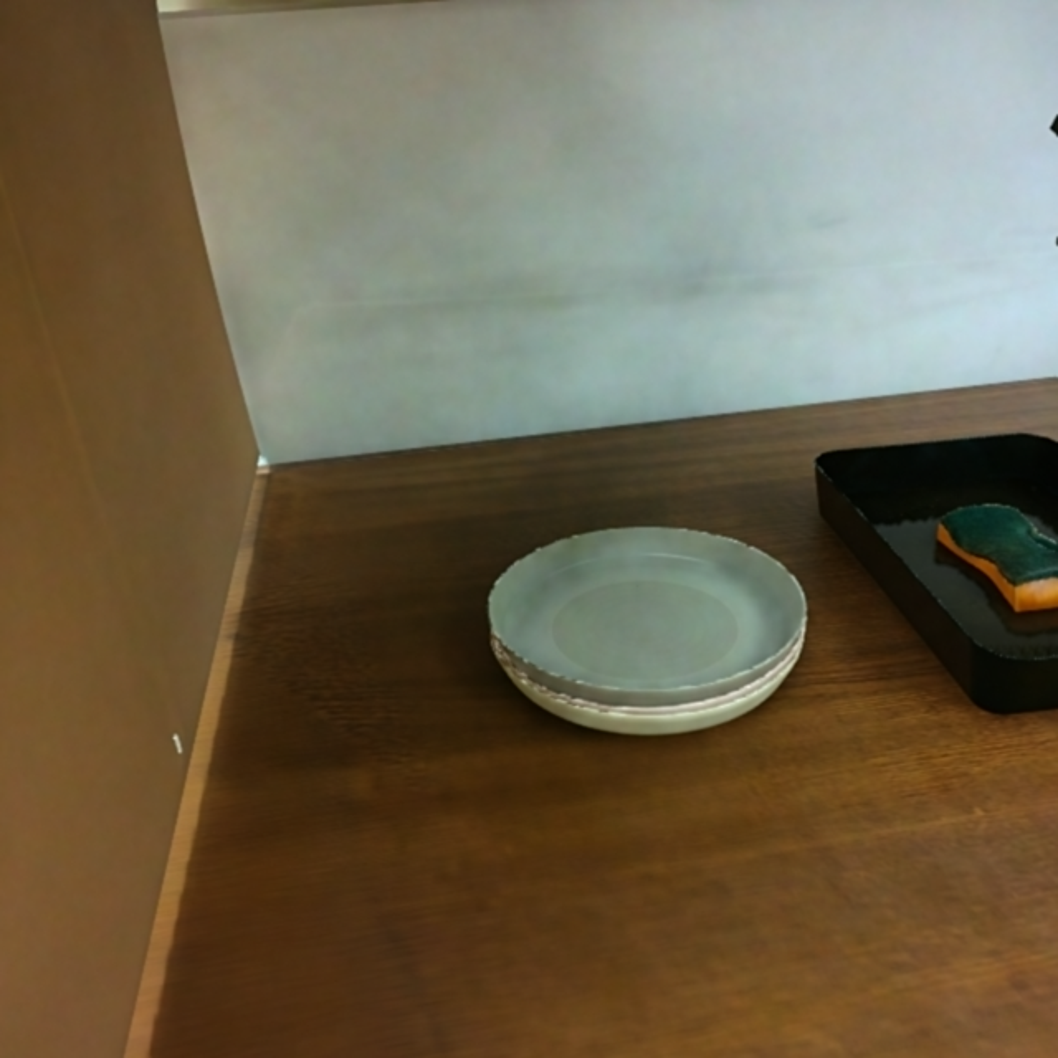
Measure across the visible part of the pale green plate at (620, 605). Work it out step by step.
Real span ≈ 18.5 cm
Opposite edges: (488, 617), (805, 617)
Span in the image = 805 − 488 = 317 px
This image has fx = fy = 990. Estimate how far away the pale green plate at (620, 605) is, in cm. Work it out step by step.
Distance = focal length × real span / span in the image = 990 × 18.5 / 317 = 57.8 cm
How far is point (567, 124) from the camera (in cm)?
78.7
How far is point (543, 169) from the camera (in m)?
0.800
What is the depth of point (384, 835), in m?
0.478
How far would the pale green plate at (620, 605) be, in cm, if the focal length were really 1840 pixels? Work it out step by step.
Distance = focal length × real span / span in the image = 1840 × 18.5 / 317 = 107.4 cm
